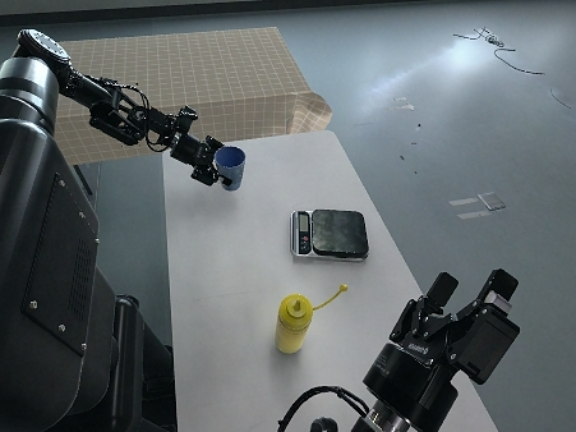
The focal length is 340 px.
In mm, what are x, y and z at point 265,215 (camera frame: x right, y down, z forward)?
(-73, -6, 977)

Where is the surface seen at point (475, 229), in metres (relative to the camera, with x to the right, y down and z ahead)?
(1.019, 0.064, 2.000)

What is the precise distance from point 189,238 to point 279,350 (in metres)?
0.369

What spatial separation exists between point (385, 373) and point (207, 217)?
0.703 meters

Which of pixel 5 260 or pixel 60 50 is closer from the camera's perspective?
pixel 5 260

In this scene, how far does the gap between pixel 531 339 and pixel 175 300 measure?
1.619 metres

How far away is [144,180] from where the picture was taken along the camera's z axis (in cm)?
197.8

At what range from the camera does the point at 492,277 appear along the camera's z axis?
1.125 ft

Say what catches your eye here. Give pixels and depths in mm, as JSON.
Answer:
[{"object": "blue cup", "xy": [224, 157], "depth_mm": 911}, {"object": "yellow seasoning bottle", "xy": [288, 336], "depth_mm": 674}]

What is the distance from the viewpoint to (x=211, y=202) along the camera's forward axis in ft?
3.232

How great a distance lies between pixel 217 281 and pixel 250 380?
0.236 meters

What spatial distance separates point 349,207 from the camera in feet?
3.362

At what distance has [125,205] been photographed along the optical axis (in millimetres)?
1857

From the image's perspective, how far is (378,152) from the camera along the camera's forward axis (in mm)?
2321

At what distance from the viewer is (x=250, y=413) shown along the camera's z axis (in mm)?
681

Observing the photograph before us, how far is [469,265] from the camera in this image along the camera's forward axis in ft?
6.073

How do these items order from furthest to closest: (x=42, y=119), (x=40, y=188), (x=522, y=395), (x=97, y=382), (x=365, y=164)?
(x=365, y=164) > (x=522, y=395) > (x=97, y=382) > (x=42, y=119) > (x=40, y=188)

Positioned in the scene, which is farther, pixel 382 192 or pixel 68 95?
pixel 382 192
